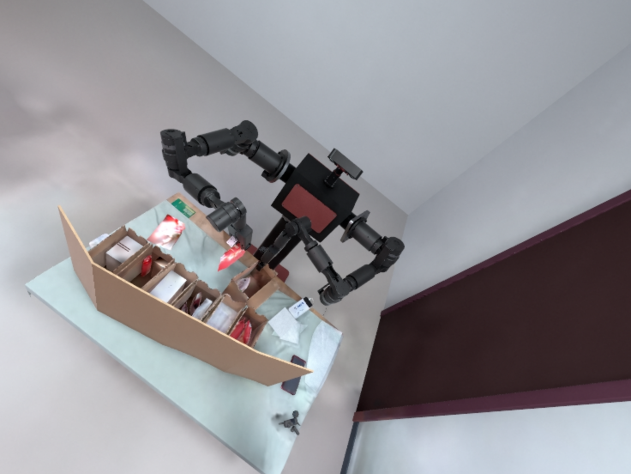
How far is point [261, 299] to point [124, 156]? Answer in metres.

around 1.61 m

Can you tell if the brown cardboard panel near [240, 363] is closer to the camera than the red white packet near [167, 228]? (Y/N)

Y

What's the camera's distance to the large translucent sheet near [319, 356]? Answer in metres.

around 1.49 m

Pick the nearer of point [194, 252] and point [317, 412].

point [194, 252]

